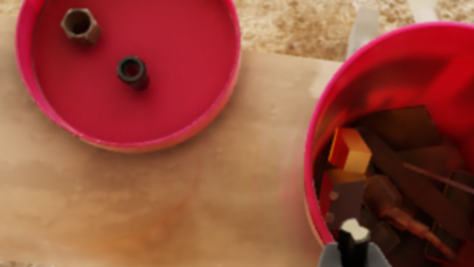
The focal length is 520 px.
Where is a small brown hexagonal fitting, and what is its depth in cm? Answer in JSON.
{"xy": [75, 18], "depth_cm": 28.8}
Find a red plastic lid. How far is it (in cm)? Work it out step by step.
Location: (72, 84)
Edges: (14, 43), (240, 43)
Size in the image = 240 − 14 = 226 px
Real size ≈ 12.0 cm
Depth = focal length × real size ÷ size in the image = 520 × 12.0 ÷ 226 = 27.6 cm
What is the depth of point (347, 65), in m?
0.204
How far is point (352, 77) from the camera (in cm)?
22.4
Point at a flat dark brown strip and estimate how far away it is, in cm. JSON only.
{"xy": [407, 176], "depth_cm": 28.3}
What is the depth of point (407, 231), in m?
0.295
